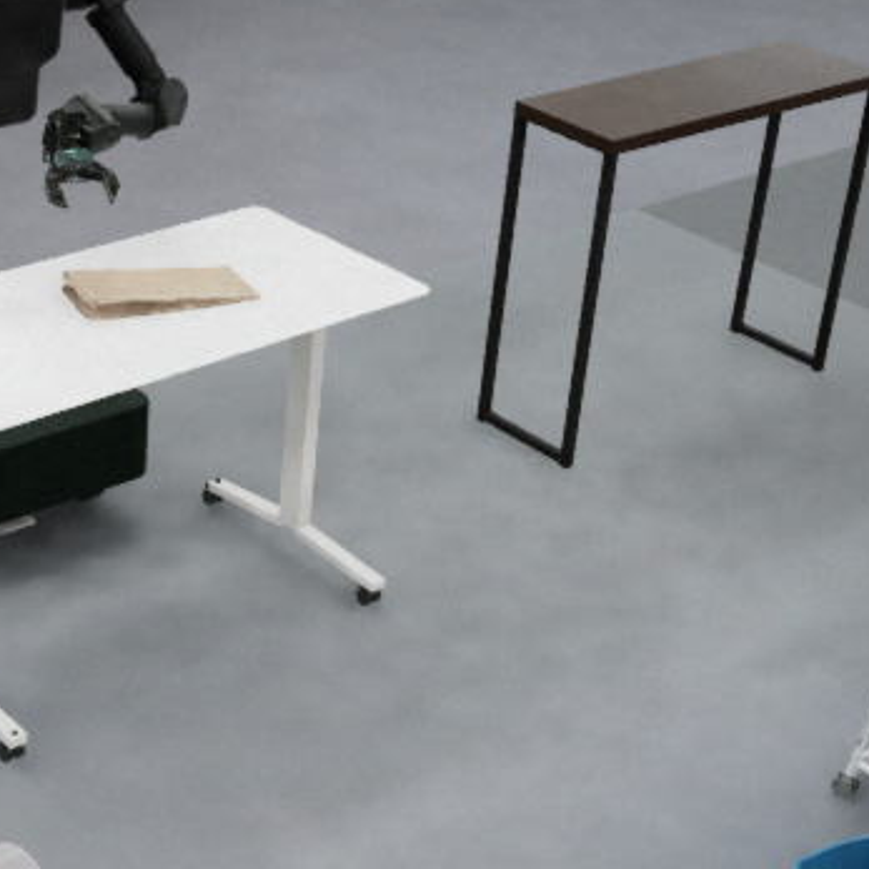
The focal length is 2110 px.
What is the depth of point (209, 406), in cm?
576.8
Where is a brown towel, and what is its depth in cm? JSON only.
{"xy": [171, 284], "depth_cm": 449.0}
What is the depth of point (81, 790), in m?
4.235
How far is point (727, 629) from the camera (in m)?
4.948
